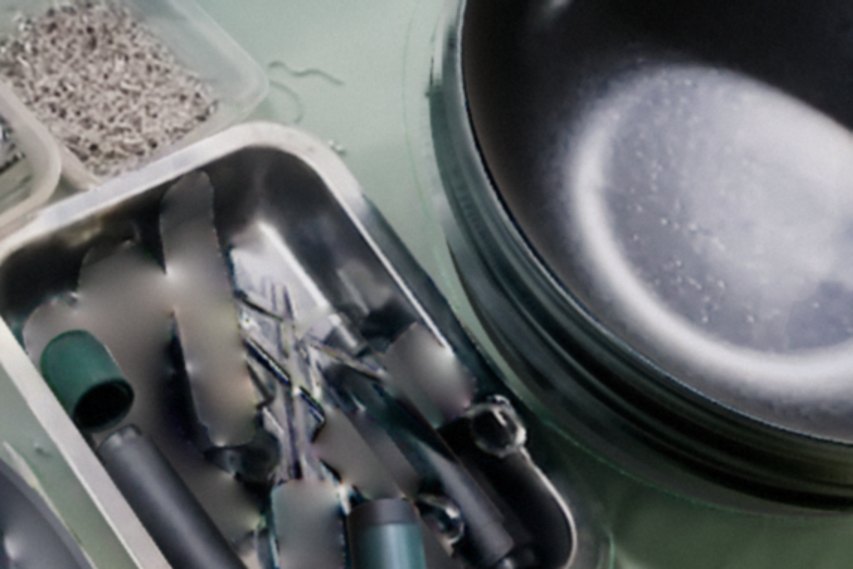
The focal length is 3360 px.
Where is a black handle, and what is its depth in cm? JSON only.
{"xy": [414, 436], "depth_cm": 139.2}
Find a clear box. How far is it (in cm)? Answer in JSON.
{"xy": [39, 144], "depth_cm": 141.0}
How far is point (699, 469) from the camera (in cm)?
134.8
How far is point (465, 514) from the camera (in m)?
1.38
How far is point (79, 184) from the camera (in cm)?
144.3
